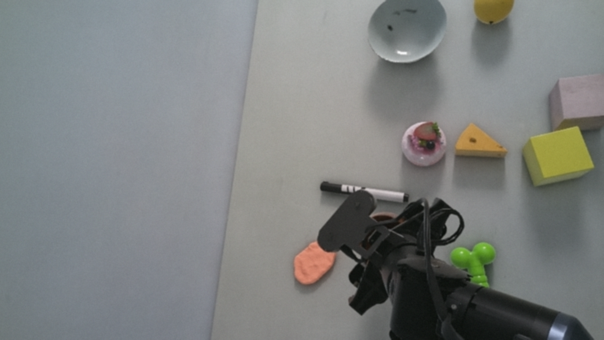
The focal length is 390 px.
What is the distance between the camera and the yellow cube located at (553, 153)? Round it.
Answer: around 0.53m
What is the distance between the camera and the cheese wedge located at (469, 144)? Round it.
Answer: around 0.59m
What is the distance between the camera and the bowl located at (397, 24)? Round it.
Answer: around 0.69m
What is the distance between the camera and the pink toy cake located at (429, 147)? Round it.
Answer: around 0.59m
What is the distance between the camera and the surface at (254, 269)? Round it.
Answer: around 0.70m
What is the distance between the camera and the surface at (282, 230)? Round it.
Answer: around 0.69m
